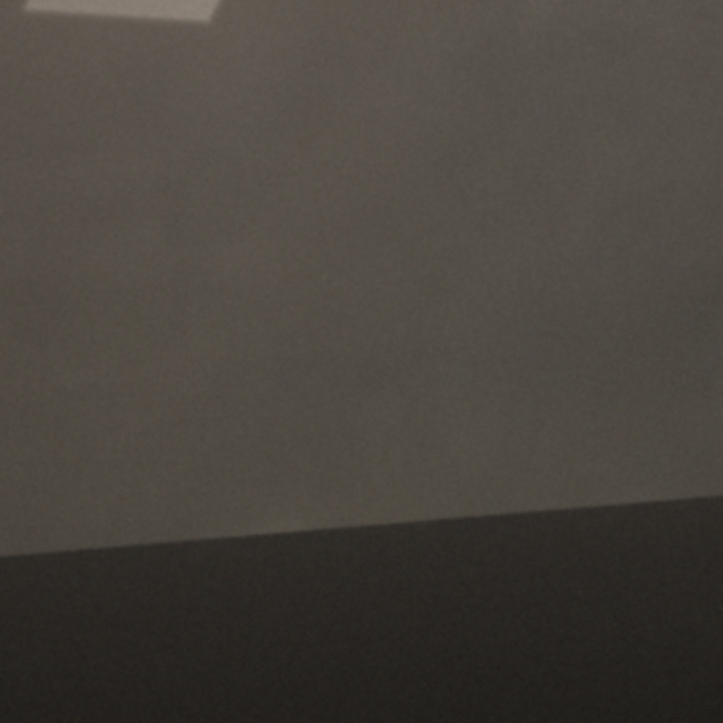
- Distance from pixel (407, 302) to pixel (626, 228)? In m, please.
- 0.17 meters
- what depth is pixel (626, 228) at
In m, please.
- 1.31 meters
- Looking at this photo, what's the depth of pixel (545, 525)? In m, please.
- 0.84 meters
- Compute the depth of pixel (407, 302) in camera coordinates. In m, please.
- 1.31 meters
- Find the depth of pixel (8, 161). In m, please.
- 1.28 meters
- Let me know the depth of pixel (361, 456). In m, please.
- 1.31 meters
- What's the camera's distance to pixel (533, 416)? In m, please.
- 1.32 meters
